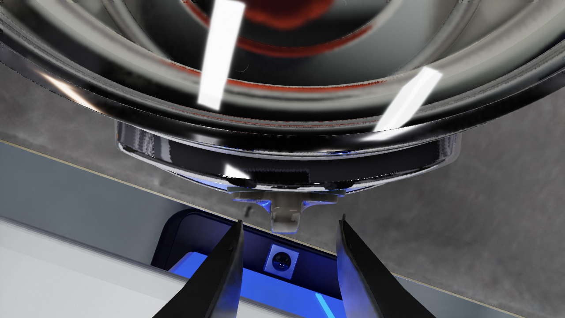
**Say whether the spot at pixel column 418, row 201 is less than 300 mm from the pincer tips. Yes or no?**
Yes.

**Relative to my fingertips, how far to the side is the spot at pixel column 144, row 175?**
86 mm to the left.

**Is the tool tip left of the spot at pixel column 17, row 297? Yes or no?**
No.

**gripper pushed 90 mm where it points... still short of the spot at pixel column 17, row 297? Yes or no?**
No.

**Vertical offset of the spot at pixel column 17, row 297 w.r.t. gripper axis, end-effector frame.**
88 mm down.

**What is the remaining forward travel for the fingers to reach the spot at pixel column 144, row 175?**
Approx. 81 mm.

